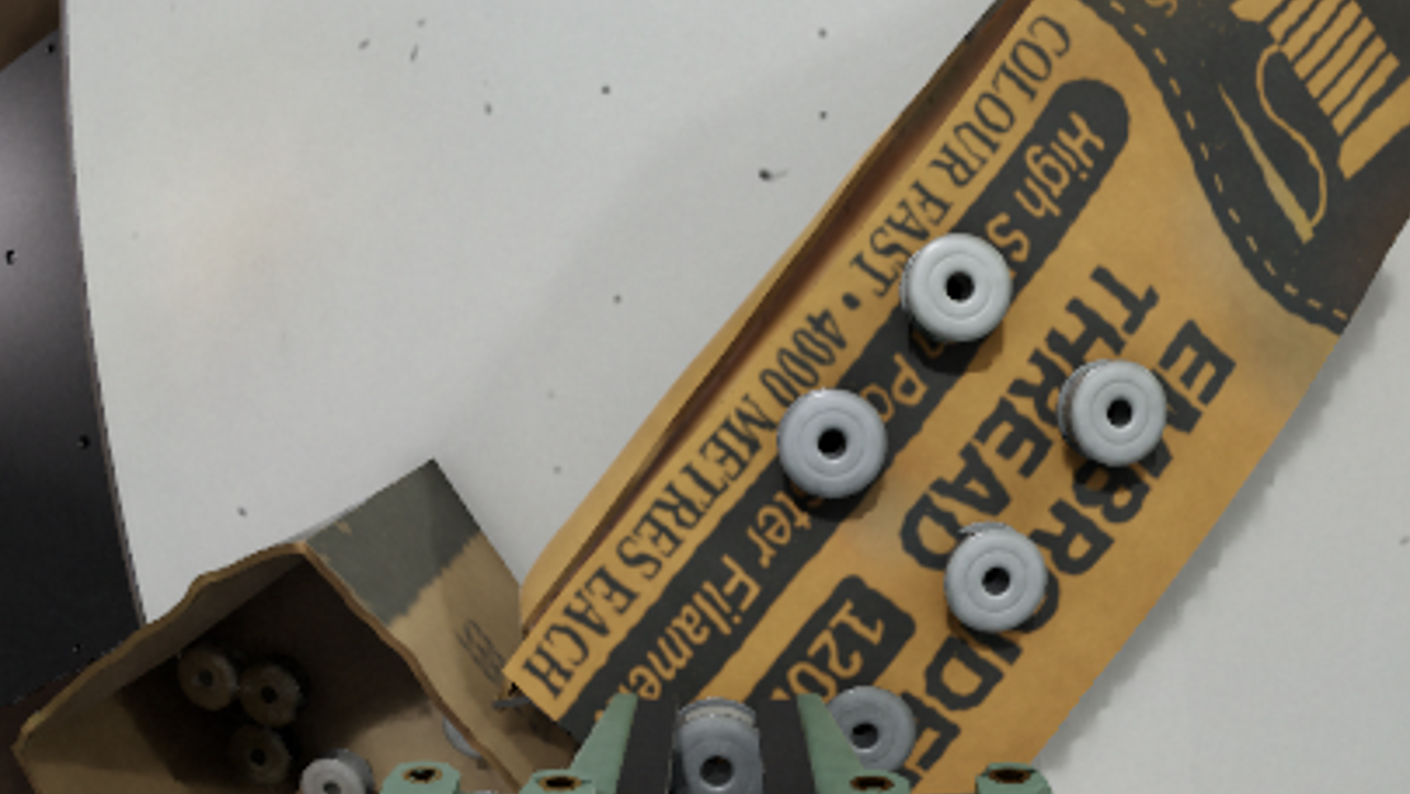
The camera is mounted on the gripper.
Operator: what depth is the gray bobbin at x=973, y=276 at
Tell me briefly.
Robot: 211 mm.
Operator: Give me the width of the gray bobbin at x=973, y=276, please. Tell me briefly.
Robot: The gray bobbin at x=973, y=276: about 24 mm.
